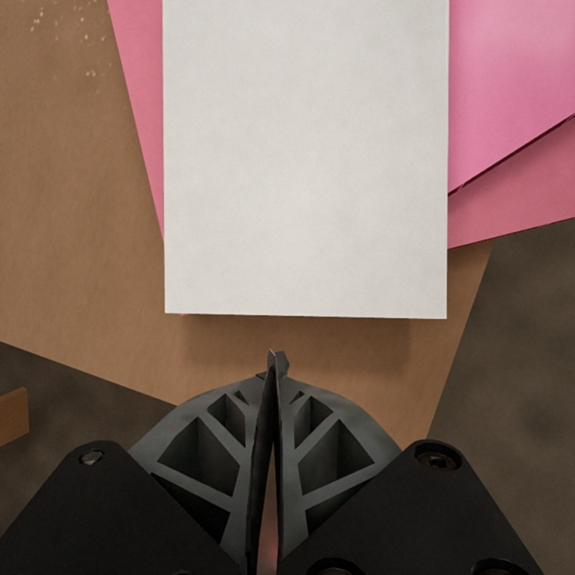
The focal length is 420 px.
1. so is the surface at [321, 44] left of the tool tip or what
nope
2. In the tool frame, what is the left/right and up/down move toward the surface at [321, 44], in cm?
2.0 right; 9.9 up
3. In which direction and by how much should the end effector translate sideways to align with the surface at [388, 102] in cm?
4.2 right
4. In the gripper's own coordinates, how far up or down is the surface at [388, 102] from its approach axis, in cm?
7.9 up
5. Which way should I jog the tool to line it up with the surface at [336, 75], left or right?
right
